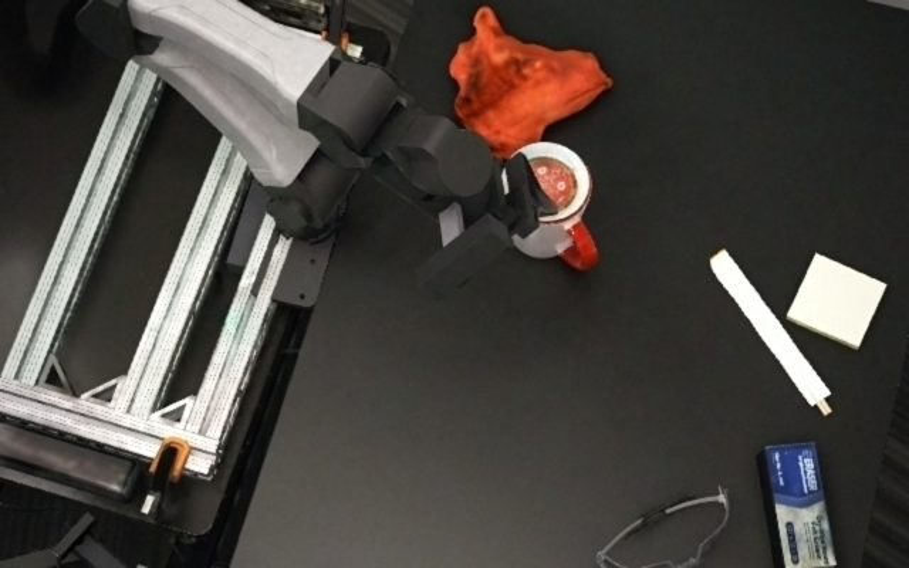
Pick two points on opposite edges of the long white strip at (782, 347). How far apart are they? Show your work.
Physical span ≈ 20.1 cm
Opposite edges: (715, 255), (830, 412)
Apparent span = √((830 − 715)² + (412 − 255)²) = 195 px
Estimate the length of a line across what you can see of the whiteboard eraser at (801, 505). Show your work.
Physical span ≈ 5.8 cm
Opposite edges: (765, 512), (824, 502)
Apparent span = √((824 − 765)² + (512 − 502)²) = 60 px
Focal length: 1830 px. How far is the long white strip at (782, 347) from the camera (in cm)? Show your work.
Depth = focal length × physical span ÷ apparent span = 1830 × 20.1 ÷ 195 = 188.6 cm
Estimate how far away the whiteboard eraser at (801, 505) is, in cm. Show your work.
Depth = focal length × physical span ÷ apparent span = 1830 × 5.8 ÷ 60 = 176.9 cm
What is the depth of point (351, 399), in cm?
186.4
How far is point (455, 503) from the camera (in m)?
1.824
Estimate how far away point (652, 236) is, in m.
1.926
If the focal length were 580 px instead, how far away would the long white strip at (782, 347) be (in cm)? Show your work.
Depth = focal length × physical span ÷ apparent span = 580 × 20.1 ÷ 195 = 59.8 cm
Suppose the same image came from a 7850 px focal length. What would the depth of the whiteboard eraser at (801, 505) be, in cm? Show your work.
Depth = focal length × physical span ÷ apparent span = 7850 × 5.8 ÷ 60 = 758.8 cm
